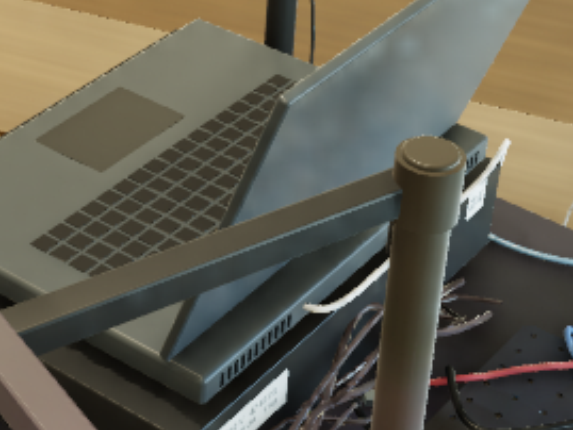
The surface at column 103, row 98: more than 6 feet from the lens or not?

no

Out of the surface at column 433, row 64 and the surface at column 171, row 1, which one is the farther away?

the surface at column 171, row 1

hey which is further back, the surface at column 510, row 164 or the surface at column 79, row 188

the surface at column 510, row 164

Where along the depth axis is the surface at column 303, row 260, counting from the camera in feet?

3.8 feet

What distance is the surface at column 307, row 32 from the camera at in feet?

6.5 feet

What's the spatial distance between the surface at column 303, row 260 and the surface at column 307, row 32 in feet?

2.8 feet

